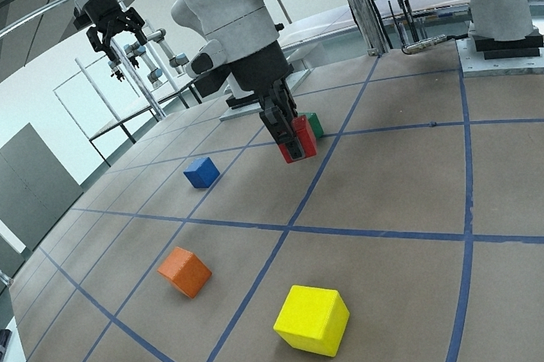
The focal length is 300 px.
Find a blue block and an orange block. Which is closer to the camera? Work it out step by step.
Blue block: at (196, 174), depth ≈ 61.8 cm
Orange block: at (181, 278), depth ≈ 38.7 cm
Compare the depths: 38.7 < 61.8
Closer: orange block
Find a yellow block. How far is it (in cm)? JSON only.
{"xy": [313, 326], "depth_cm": 23.8}
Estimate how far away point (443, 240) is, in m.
0.29
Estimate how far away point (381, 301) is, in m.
0.28
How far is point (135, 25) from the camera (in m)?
0.58
